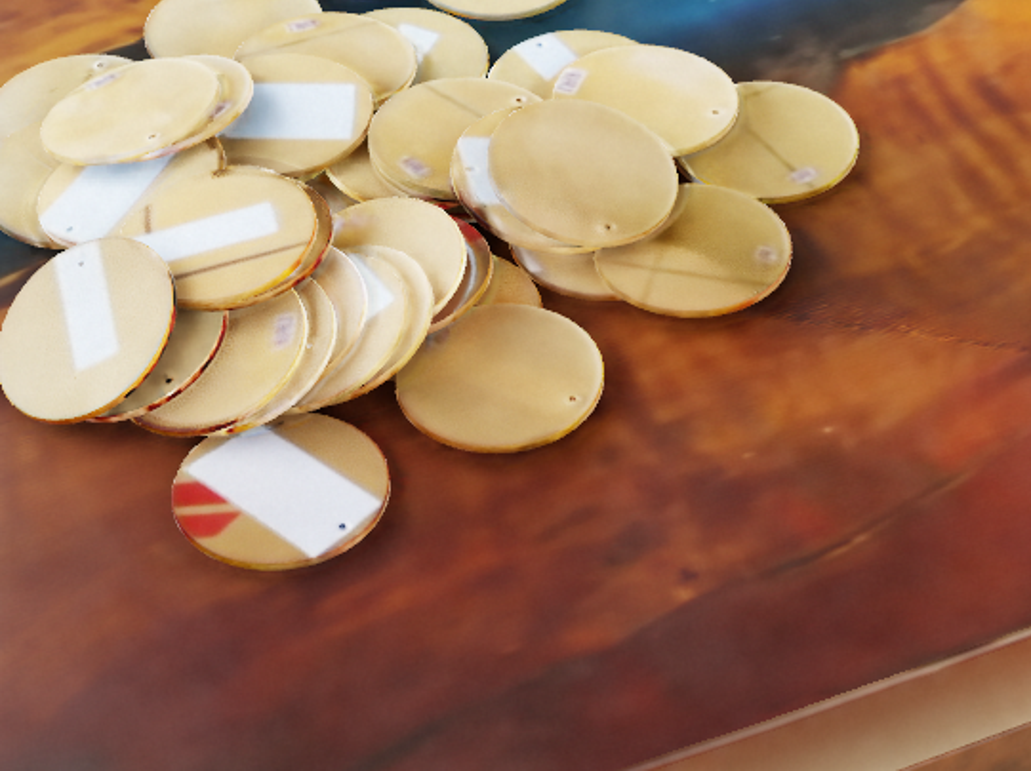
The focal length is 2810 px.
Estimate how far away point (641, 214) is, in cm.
72.6
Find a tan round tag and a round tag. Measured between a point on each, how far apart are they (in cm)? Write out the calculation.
Tan round tag: pixel (119, 296), depth ~ 68.8 cm
Round tag: pixel (319, 469), depth ~ 66.7 cm
Gap in the image plane ~ 6.6 cm
Depth gap = 68.8 - 66.7 = 2.1 cm
Distance = sqrt(gap in the image plane**2 + depth gap**2) = sqrt(6.6**2 + 2.1**2) = 6.9 cm
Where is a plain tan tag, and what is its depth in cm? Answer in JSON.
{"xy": [523, 381], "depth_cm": 68.6}
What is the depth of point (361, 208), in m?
0.724
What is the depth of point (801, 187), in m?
0.743
